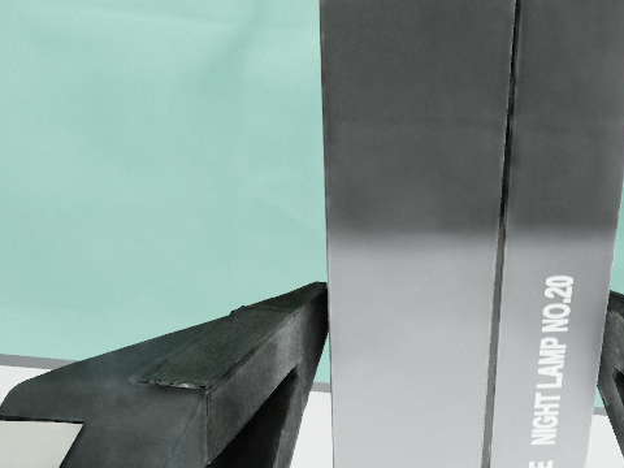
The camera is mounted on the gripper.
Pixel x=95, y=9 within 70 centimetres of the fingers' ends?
yes
